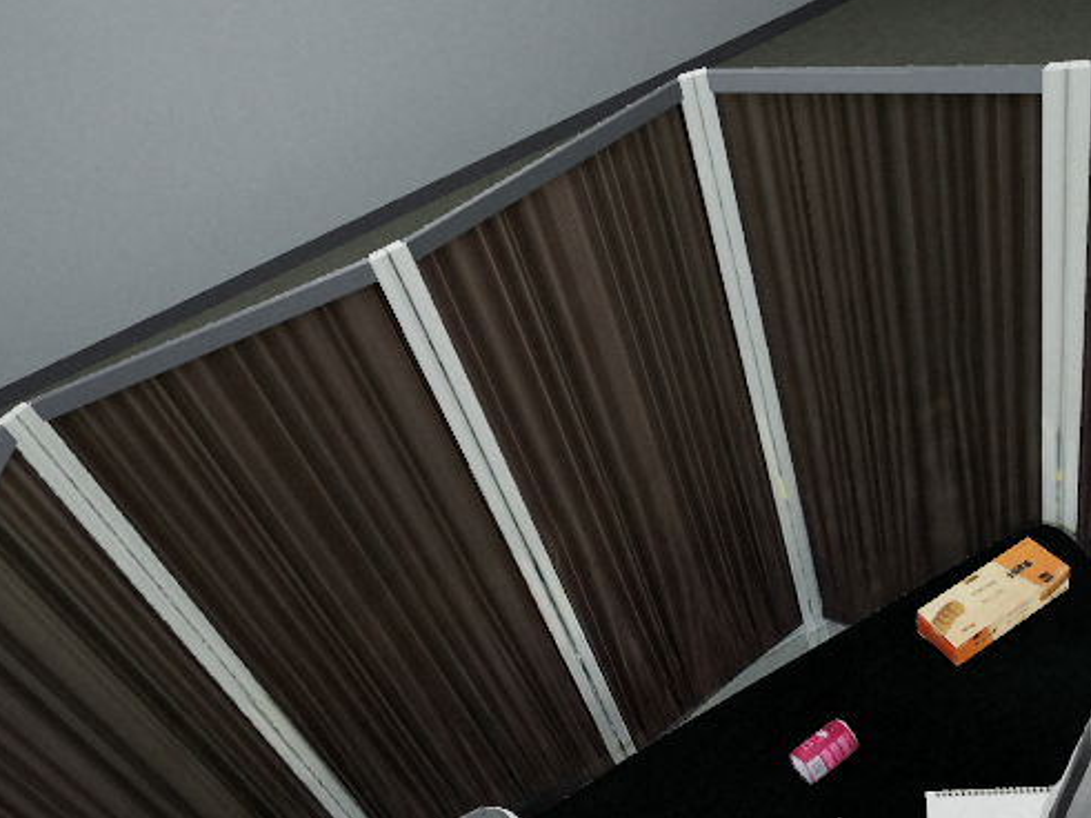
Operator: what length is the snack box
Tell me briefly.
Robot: Probably 0.8 ft.
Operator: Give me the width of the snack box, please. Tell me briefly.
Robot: Around 0.3 ft, I'd say.
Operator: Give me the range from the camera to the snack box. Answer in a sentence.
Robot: I'd say 5.1 ft.
